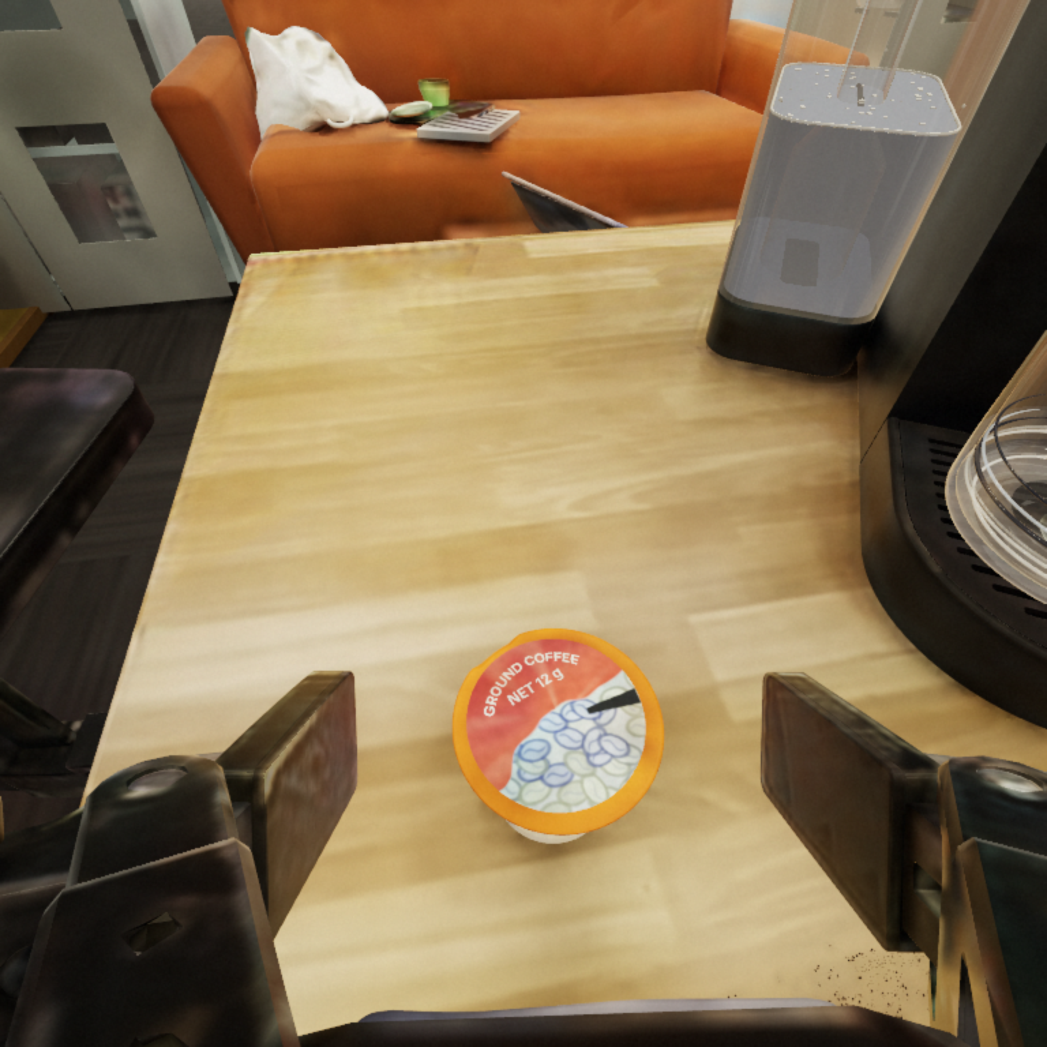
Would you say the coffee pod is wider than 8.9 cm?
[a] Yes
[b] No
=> [b] No
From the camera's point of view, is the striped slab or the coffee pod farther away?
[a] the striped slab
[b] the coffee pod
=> [a] the striped slab
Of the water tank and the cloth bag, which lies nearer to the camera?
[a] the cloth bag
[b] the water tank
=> [b] the water tank
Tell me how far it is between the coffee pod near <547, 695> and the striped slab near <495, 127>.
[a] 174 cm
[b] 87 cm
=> [a] 174 cm
